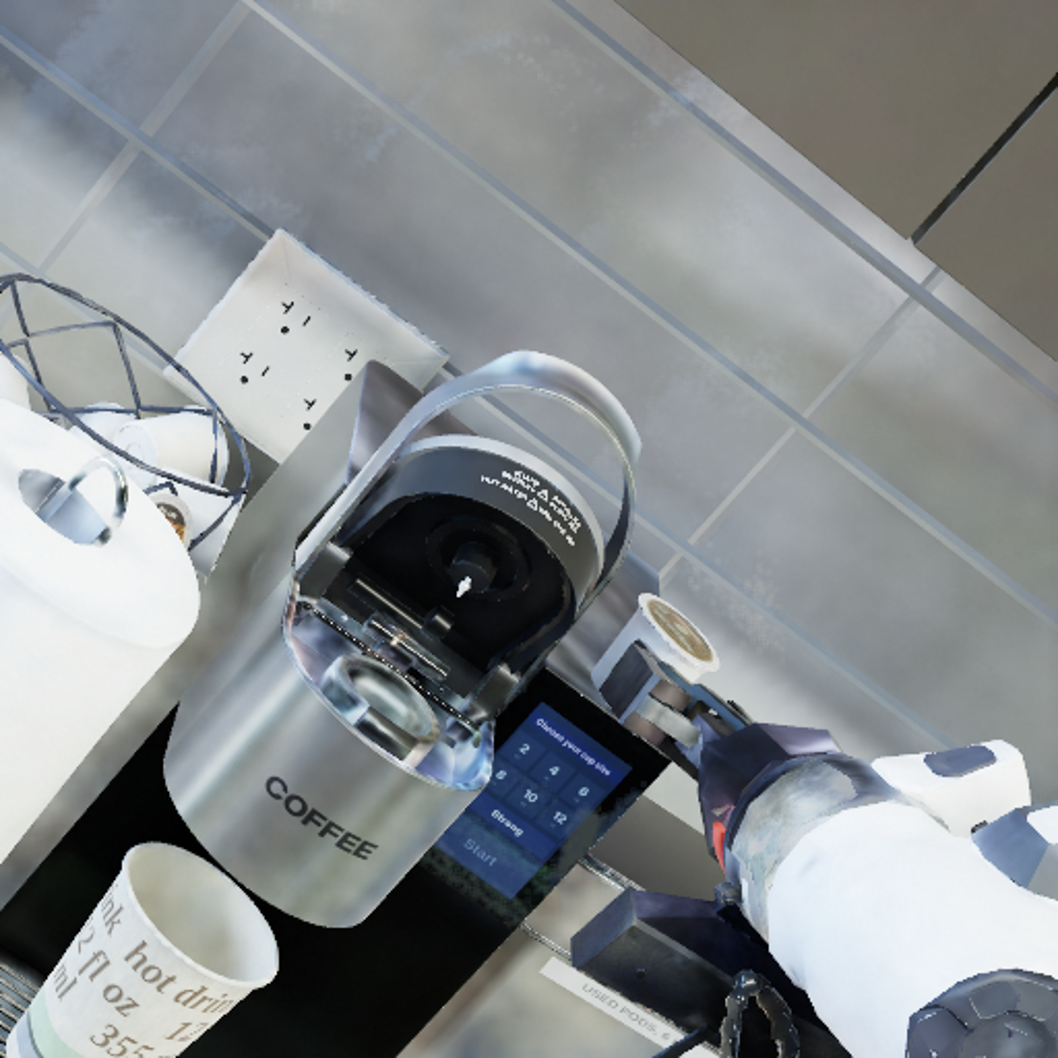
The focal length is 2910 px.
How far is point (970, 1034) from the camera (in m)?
1.062
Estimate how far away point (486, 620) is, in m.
1.371
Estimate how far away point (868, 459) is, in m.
1.717
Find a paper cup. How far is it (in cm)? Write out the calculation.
Pixel: (182, 961)
Edges: (74, 938), (210, 1026)
Span in pixels = √((210 - 74)² + (1026 - 938)²) = 162 px
Actual span ≈ 7.5 cm
Distance = focal length · actual span / span in pixels = 2910 · 7.5 / 162 = 134.7 cm
